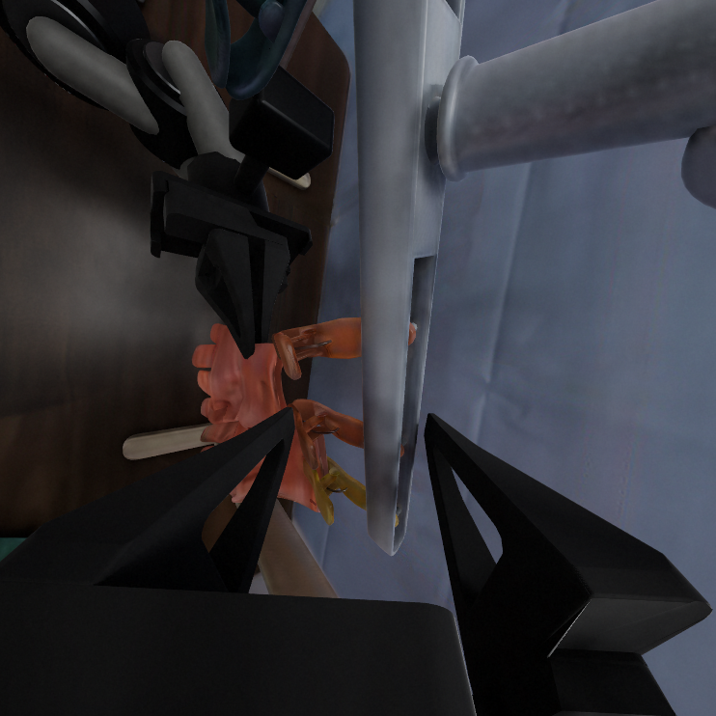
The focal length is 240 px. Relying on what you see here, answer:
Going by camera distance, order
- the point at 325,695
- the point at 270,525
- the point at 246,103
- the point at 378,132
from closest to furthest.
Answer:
1. the point at 325,695
2. the point at 378,132
3. the point at 246,103
4. the point at 270,525

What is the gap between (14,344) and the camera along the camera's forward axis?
0.790 ft

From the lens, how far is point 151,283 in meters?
0.305

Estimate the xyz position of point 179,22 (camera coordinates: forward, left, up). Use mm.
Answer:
(298, 220, 416)

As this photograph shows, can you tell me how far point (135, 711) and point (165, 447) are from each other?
0.377 metres

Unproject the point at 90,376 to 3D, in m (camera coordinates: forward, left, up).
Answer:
(0.277, 0.305, -0.021)

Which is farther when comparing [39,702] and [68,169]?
[68,169]

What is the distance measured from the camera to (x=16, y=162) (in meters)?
0.231

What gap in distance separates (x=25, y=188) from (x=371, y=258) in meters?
0.390

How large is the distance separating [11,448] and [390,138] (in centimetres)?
42.8

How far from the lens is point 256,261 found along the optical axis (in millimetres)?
176

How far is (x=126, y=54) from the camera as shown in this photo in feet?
0.500

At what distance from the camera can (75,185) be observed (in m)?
0.256

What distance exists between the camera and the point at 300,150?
12.6 cm

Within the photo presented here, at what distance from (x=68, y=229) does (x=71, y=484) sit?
282 millimetres

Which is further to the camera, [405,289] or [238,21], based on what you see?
[238,21]

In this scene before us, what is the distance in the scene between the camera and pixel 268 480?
0.094 m
